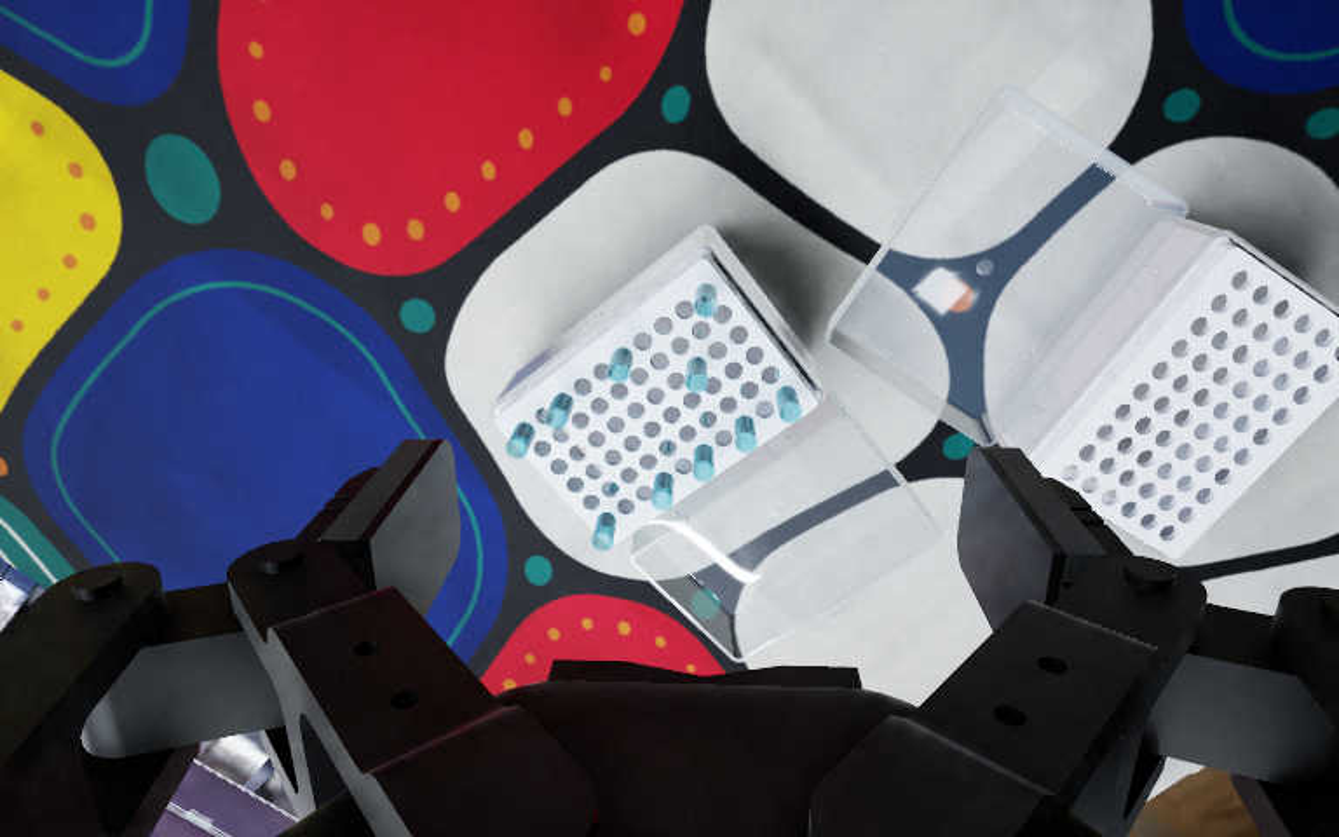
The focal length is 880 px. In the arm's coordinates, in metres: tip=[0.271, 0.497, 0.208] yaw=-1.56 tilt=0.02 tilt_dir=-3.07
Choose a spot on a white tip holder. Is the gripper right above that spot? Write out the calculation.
White tip holder: at (1045, 311)
Going straight down, the gripper lands at: (709, 246)
Gap right in the image ≈ 0.147 m
Gap up in the image ≈ -0.035 m
Image right, in the arm's axes = (cos(yaw), sin(yaw)) = (cos(-1.56), sin(-1.56)) = (0.011, -1.000)
Image up, in the arm's axes = (-sin(yaw), cos(yaw)) = (1.000, 0.011)
Move = gap right * image right + gap up * image up = 0.147 * (0.011, -1.000) + (-0.035) * (1.000, 0.011) = (-0.033, -0.147) m
New position = tip + move = (0.271, 0.497) + (-0.033, -0.147) = (0.238, 0.350) m
Length of the move = sqrt((-0.033)^2 + (-0.147)^2) = 0.151 m
Lined up (within 0.02 m)? 0.151 >= 0.02, so no
